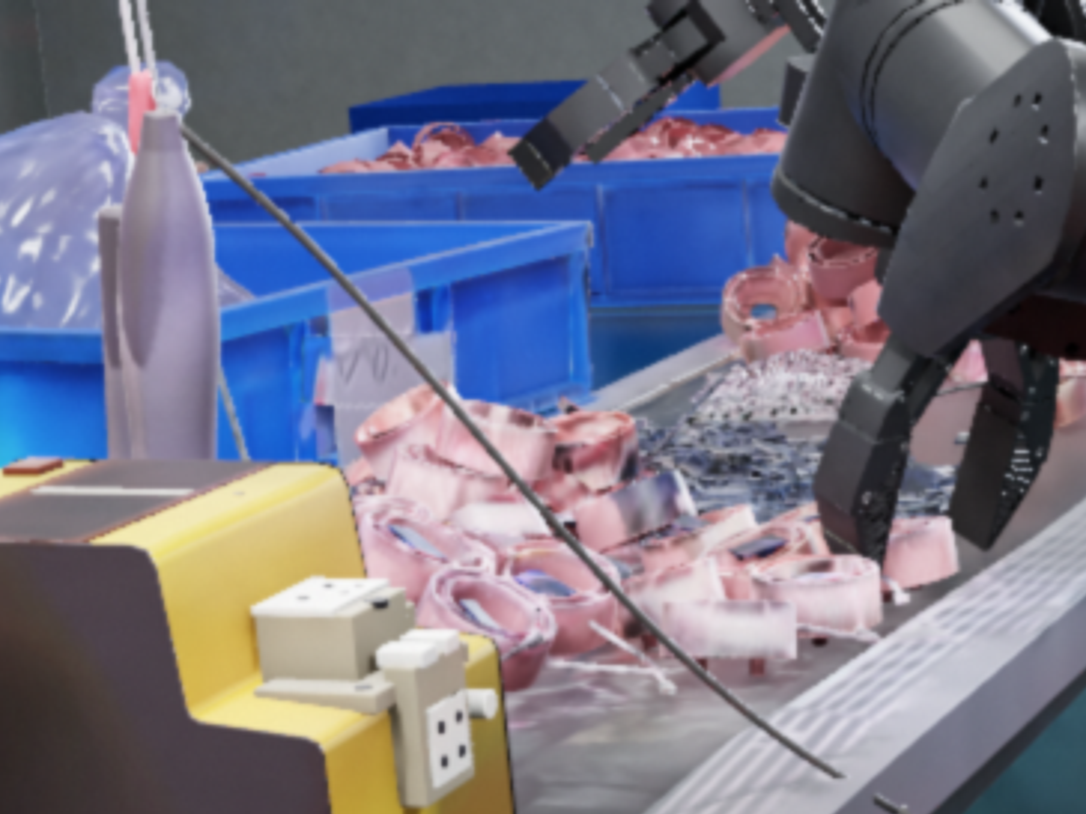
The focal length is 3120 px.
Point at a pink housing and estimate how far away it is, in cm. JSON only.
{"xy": [917, 562], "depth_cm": 138.5}
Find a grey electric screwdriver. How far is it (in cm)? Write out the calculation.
Position in the image: (153, 287)
Endpoints: (98, 232), (211, 227)
Size in the image = sqrt((211 - 98)**2 + (232 - 227)**2) = 113 px
Real size ~ 4.0 cm
Distance from the camera = focal length * real size / size in the image = 3120 * 4.0 / 113 = 110.4 cm
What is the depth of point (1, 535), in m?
0.94
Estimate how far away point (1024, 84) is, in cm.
95.4
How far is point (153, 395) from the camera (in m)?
1.06
